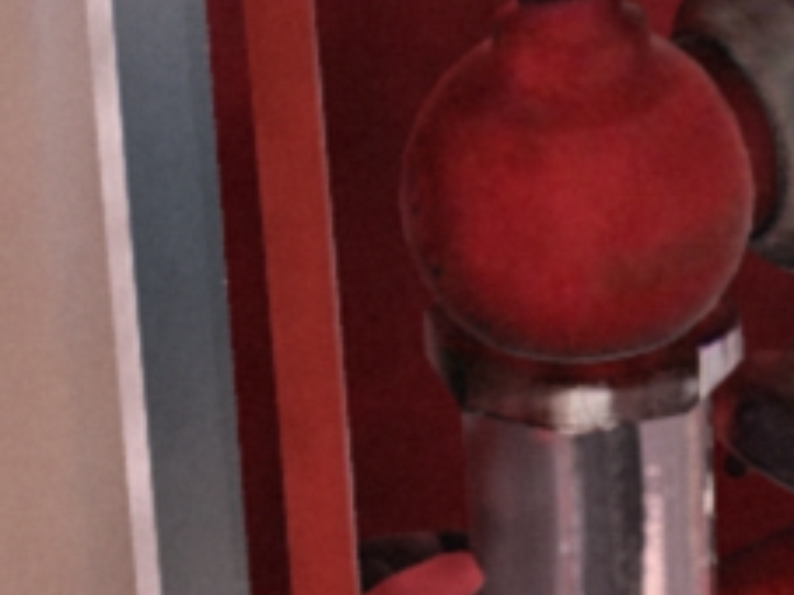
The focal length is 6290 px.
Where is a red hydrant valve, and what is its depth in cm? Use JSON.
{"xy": [540, 159], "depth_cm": 197.5}
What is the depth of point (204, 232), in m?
1.774
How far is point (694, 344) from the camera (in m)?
2.031
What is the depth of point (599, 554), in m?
2.055
